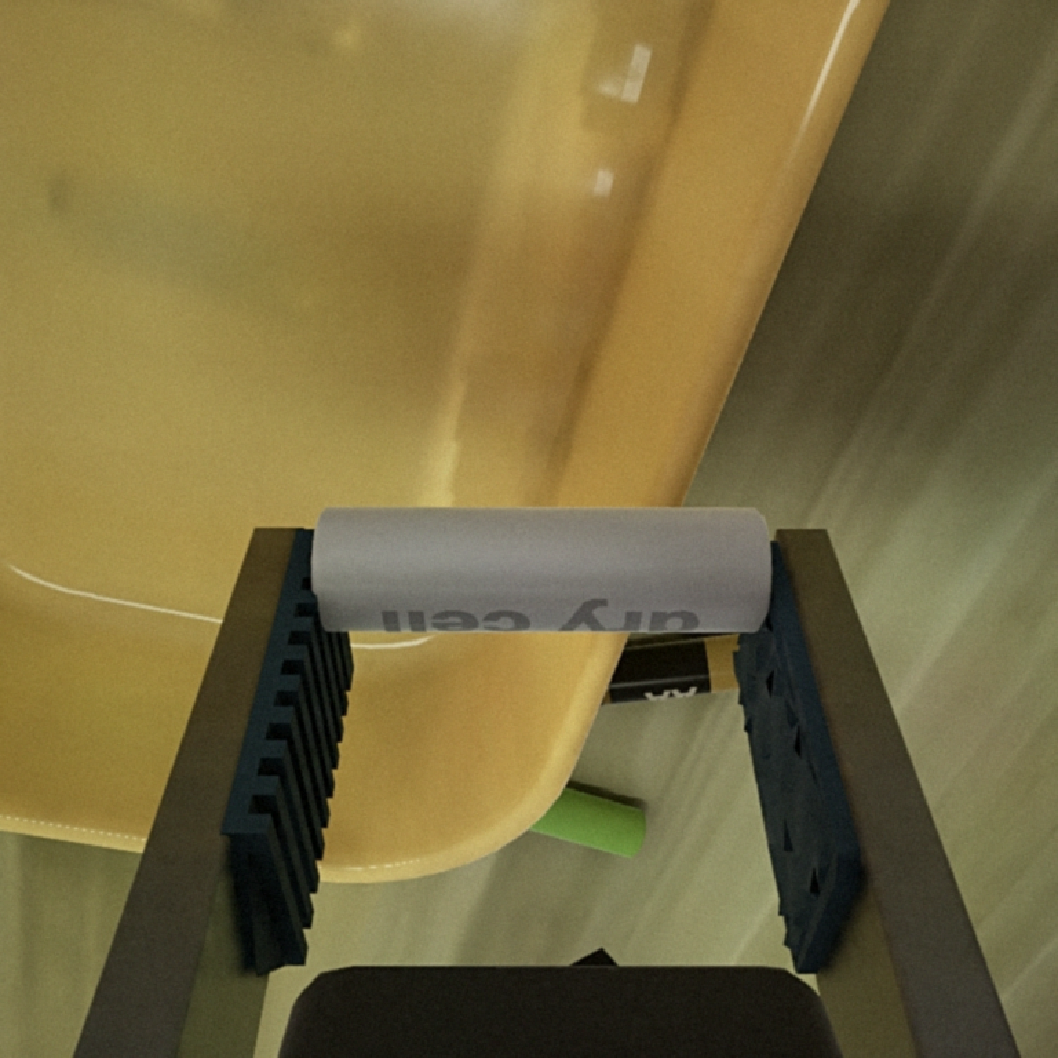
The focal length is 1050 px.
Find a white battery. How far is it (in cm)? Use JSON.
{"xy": [642, 583], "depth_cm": 11.3}
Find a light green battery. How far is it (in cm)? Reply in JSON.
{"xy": [623, 824], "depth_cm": 30.2}
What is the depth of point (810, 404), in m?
0.236
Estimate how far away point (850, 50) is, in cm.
13.7
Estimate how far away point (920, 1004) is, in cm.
8.0
